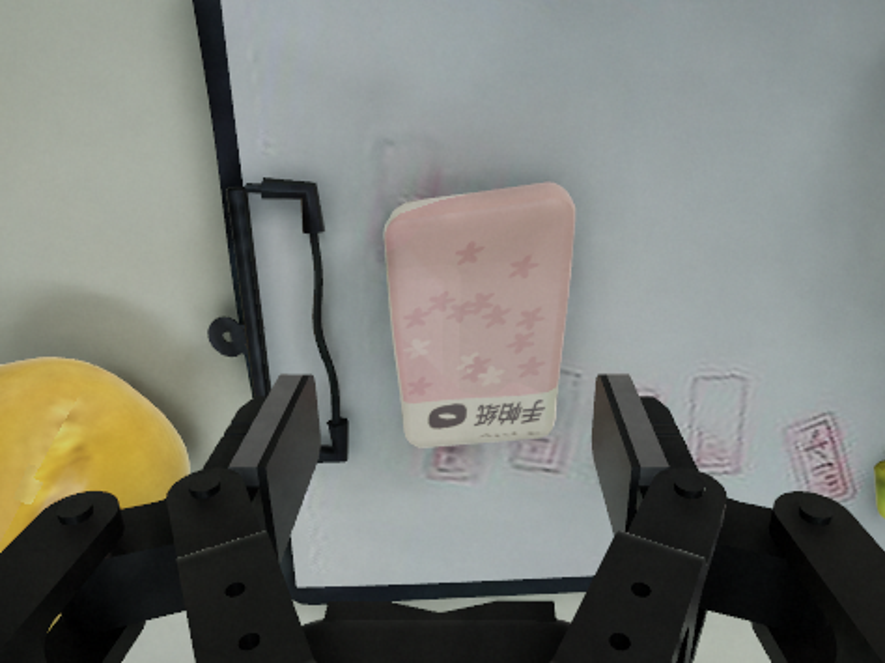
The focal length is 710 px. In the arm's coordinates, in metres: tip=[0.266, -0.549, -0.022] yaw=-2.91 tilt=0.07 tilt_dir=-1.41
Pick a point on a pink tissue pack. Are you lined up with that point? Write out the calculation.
Pink tissue pack: at (518, 249)
Spot straight below the gripper: (459, 338)
Offset right in the image ≈ 0.017 m
Offset up in the image ≈ 0.027 m
Image right, in the arm's axes = (cos(yaw), sin(yaw)) = (cos(-2.91), sin(-2.91)) = (-0.973, -0.230)
Image up, in the arm's axes = (-sin(yaw), cos(yaw)) = (0.230, -0.973)
Move = offset right * image right + offset up * image up = 0.017 * (-0.973, -0.230) + 0.027 * (0.230, -0.973) = (-0.010, -0.030) m
Target = tip + move = (0.266, -0.549) + (-0.010, -0.030) = (0.256, -0.579) m
Length of the move = sqrt((-0.010)^2 + (-0.030)^2) = 0.032 m
Lined up (within 0.02 m)? 0.032 >= 0.02, so no
